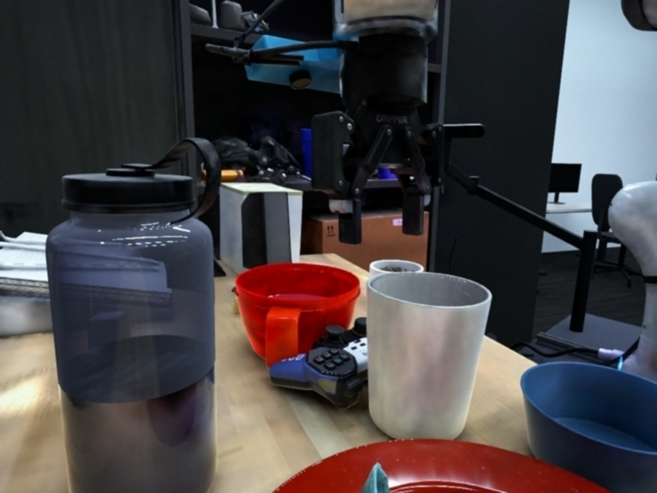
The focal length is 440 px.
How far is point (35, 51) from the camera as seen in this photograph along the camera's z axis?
0.945 m

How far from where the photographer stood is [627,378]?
364mm

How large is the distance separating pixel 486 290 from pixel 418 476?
0.148 m

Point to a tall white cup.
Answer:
(412, 384)

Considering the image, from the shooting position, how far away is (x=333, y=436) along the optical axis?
353mm

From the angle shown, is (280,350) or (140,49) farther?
(140,49)

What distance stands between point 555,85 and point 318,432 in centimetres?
167.1

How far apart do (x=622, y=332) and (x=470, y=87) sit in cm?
93.3

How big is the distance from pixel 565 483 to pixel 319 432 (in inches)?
6.94

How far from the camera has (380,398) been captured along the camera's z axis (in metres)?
0.351

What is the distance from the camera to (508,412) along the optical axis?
1.300ft

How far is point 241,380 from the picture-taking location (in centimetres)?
43.5

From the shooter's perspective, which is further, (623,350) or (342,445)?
(623,350)

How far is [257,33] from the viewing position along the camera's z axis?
1.571m

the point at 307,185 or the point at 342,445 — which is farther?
the point at 307,185

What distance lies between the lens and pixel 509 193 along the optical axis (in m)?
1.664

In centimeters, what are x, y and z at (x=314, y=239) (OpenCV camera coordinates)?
(-4.6, -2.4, 141.4)

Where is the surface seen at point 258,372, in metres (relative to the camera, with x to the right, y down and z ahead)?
(-0.072, 0.129, 0.451)

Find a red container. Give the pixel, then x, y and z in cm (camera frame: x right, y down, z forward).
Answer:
(303, 291), at (-3.3, 5.8, 56.7)
